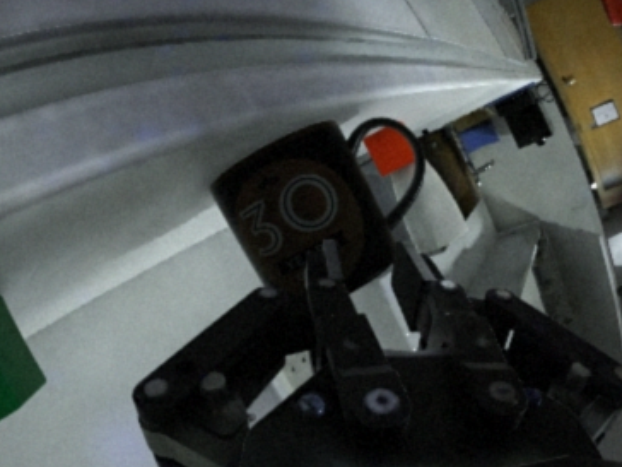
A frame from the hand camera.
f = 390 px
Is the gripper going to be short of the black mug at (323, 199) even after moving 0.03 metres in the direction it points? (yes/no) Yes.
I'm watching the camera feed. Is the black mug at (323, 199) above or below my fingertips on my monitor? Above.
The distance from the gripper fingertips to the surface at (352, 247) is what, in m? 0.040
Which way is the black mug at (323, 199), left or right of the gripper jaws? left
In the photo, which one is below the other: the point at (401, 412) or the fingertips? The point at (401, 412).
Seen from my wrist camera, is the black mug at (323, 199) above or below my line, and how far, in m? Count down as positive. -0.014
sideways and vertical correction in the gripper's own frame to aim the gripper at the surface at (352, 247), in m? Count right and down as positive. [-0.001, 0.011]
